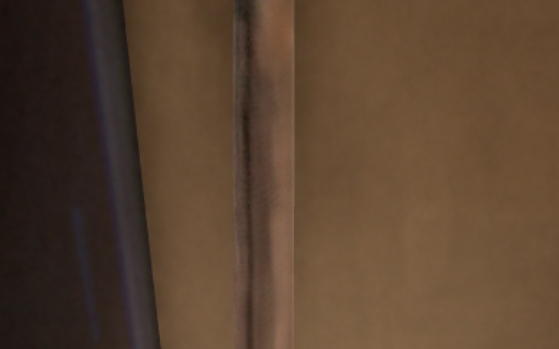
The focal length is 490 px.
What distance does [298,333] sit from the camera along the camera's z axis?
13.4 cm

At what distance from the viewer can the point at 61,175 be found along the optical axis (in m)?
0.08

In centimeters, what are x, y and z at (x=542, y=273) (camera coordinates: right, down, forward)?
(6.9, 2.6, 12.8)

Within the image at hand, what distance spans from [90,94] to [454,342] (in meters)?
0.11

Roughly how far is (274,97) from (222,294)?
2.64 inches

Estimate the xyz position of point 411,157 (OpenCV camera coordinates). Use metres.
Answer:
(0.032, -0.003, 0.122)

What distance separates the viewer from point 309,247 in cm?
12.8

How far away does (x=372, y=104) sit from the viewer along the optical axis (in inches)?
4.70

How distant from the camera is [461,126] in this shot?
0.12 metres

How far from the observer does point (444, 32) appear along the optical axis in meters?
0.12

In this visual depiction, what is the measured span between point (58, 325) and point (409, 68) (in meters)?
0.09

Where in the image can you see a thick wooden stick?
(261, 124)

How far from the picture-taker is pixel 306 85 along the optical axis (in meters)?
0.12

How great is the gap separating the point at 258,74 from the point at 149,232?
2.44 inches

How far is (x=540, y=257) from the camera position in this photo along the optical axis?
127 millimetres
